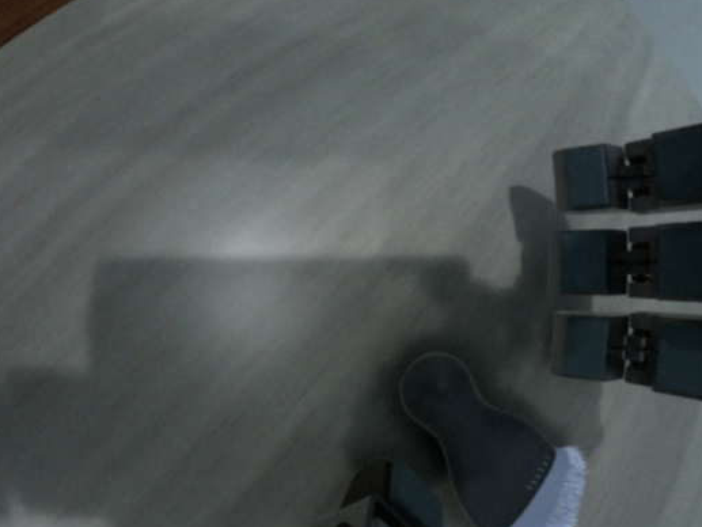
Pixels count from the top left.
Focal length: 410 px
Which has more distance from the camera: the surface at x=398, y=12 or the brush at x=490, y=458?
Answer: the surface at x=398, y=12
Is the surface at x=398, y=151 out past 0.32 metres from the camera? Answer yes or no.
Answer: no
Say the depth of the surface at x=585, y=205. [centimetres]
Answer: about 12.9 centimetres
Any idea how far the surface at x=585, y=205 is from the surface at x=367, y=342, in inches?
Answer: about 3.6 inches
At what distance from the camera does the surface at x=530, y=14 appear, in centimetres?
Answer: about 21.7 centimetres
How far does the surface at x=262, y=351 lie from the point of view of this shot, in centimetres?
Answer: about 12.1 centimetres
